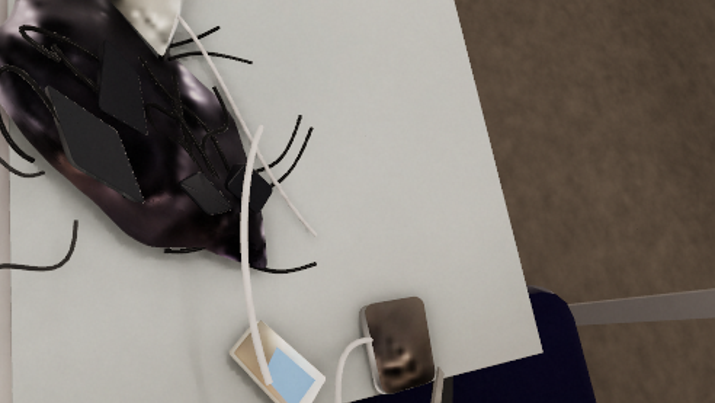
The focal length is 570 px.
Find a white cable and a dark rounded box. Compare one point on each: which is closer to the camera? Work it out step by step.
White cable: pixel (244, 191), depth ≈ 33.3 cm
Dark rounded box: pixel (390, 358), depth ≈ 42.7 cm
Compare the depths: 33.3 < 42.7
Answer: white cable
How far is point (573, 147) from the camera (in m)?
1.557
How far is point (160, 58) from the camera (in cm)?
43.7
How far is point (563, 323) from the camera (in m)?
0.665
